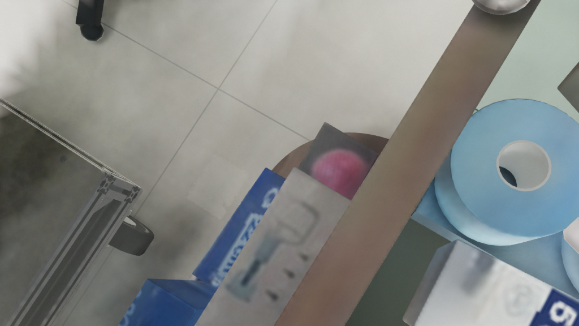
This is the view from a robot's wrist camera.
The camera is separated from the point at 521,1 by 123 mm.
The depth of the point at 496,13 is 125 mm.
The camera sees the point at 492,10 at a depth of 125 mm.
